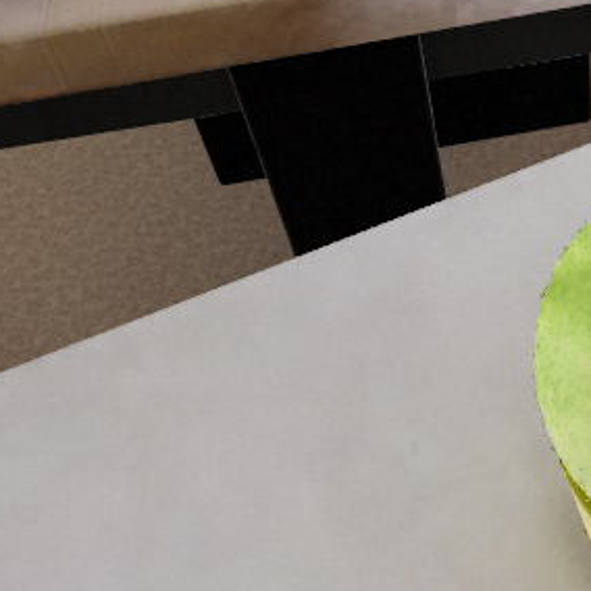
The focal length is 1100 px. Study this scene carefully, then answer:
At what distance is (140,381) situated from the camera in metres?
0.26

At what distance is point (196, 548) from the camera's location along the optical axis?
0.23 m

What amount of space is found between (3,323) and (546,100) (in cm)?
89.1

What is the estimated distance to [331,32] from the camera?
404mm

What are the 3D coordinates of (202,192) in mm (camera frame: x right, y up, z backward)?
(-127, 144, -1558)

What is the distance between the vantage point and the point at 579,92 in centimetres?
81.7

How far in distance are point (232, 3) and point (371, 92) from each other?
0.07 metres

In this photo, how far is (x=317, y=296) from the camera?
26.2 centimetres

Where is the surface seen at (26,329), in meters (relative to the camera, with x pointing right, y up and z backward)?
(-0.342, -0.043, -1.470)

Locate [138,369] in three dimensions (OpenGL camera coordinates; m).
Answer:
(-0.036, -0.017, -0.261)

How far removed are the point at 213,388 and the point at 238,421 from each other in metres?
0.01

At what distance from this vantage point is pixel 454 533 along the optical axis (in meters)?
0.22

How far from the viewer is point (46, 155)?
5.510 ft

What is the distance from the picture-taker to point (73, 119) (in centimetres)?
47.8

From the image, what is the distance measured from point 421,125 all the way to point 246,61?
3.18 inches

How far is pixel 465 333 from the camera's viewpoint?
0.807 ft
